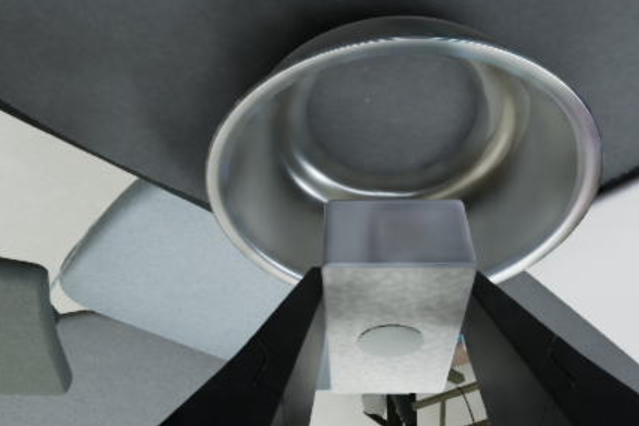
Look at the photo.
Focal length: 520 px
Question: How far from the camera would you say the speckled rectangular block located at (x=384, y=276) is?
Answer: 12.0 cm

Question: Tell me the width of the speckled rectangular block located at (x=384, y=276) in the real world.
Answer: 3.5 cm

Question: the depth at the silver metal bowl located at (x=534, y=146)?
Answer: 19.6 cm

